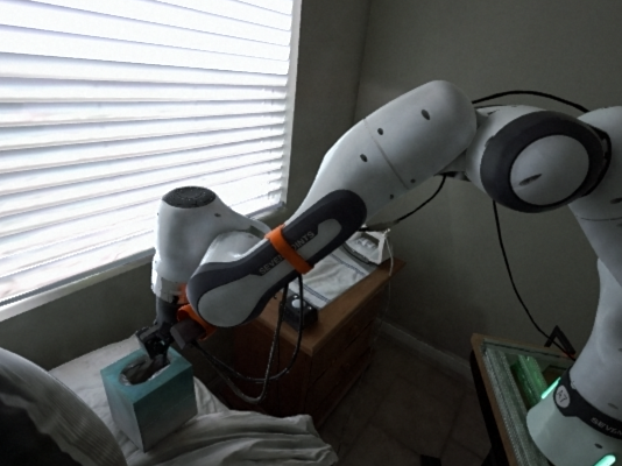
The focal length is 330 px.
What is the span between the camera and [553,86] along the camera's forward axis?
104.6cm

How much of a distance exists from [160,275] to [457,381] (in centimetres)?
161.9

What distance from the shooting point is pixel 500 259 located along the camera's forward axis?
132.3 cm

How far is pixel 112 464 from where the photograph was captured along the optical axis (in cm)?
47.9

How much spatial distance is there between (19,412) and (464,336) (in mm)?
1596

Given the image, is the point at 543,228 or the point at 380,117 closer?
the point at 380,117

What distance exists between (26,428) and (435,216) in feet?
4.61

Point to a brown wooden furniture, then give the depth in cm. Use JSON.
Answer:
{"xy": [331, 371], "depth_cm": 126.7}

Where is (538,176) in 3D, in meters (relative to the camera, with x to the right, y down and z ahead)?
(0.220, -0.054, 0.306)

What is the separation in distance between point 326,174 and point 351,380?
1.30 metres

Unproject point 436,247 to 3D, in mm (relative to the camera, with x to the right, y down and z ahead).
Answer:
(579, 67, 1488)

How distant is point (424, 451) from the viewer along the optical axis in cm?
130.9

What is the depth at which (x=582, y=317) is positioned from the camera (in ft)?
3.92

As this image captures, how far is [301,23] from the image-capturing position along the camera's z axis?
109.6cm

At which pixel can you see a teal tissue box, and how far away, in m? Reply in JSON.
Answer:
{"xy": [149, 415], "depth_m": 0.584}

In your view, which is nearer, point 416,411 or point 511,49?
point 511,49

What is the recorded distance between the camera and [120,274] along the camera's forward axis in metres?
0.93

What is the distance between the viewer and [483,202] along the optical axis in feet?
4.25

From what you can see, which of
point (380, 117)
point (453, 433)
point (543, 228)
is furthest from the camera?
point (453, 433)
